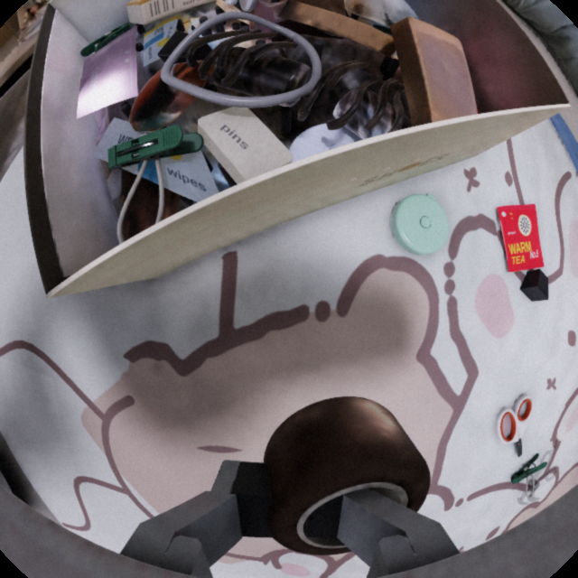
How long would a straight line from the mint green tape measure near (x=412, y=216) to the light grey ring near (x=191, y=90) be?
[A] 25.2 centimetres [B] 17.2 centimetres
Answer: [B] 17.2 centimetres
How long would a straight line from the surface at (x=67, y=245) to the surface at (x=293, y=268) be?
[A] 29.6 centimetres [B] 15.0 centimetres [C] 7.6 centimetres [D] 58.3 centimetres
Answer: [B] 15.0 centimetres
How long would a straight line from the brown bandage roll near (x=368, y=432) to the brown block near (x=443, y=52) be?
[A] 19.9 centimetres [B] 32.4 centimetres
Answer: [A] 19.9 centimetres
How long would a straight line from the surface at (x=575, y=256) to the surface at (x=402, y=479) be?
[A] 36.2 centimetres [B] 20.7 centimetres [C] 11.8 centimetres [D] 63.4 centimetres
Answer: [A] 36.2 centimetres
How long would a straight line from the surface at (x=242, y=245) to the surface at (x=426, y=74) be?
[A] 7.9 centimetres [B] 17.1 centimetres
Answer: [B] 17.1 centimetres
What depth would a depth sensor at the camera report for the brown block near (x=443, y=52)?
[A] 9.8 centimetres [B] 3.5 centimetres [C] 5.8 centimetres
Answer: [A] 9.8 centimetres
